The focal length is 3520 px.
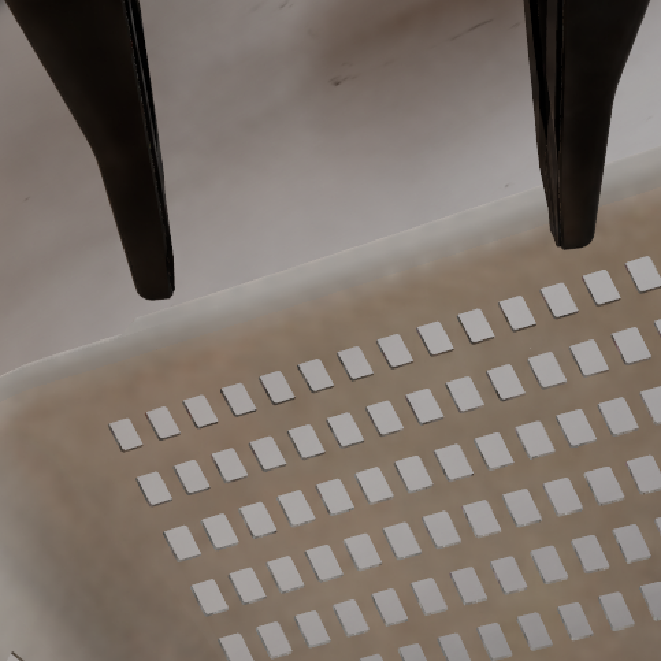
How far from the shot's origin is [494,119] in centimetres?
100.6

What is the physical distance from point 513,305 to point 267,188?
0.156 metres

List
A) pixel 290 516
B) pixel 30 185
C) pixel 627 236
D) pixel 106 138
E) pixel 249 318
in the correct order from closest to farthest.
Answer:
pixel 106 138, pixel 627 236, pixel 249 318, pixel 290 516, pixel 30 185

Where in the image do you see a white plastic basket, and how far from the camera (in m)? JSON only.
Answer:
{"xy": [10, 479], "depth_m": 0.782}

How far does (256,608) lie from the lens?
78.0 cm

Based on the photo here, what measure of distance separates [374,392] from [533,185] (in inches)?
9.11

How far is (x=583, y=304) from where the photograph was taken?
712mm

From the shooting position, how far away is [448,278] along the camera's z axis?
0.721m

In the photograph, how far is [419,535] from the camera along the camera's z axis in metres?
0.755

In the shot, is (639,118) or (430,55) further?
(430,55)

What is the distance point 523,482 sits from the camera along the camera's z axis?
2.422ft

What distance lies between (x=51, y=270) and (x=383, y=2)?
135mm

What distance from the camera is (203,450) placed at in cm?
76.6

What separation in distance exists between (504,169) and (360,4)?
15.7 cm

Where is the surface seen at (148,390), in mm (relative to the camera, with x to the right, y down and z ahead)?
(-39, 13, 764)

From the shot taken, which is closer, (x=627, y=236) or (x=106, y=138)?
(x=106, y=138)

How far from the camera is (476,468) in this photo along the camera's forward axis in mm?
742

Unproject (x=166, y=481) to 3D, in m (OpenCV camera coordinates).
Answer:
(-0.036, 0.033, 0.774)
